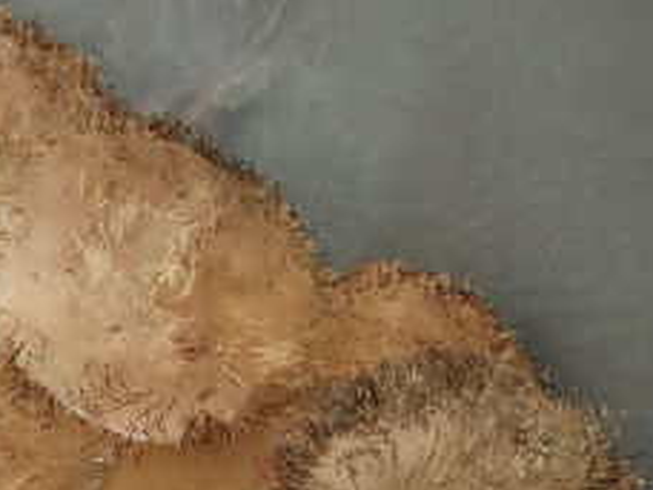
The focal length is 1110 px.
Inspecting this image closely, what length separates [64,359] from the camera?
220 millimetres

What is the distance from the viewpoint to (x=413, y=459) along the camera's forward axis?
4.81 inches

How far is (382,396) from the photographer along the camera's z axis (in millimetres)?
134

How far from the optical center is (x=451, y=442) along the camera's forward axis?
12.3 cm

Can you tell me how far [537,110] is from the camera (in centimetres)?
29.5

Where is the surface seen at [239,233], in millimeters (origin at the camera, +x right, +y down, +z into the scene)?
(-16, -2, 222)

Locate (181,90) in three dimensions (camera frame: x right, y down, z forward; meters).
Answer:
(-0.049, -0.054, 0.405)

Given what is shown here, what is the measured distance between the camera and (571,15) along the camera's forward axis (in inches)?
11.79

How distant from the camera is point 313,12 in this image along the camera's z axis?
1.225 ft

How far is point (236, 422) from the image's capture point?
0.725 ft

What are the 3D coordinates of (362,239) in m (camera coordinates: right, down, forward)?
(0.011, -0.002, 0.320)

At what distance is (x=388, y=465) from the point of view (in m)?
0.12
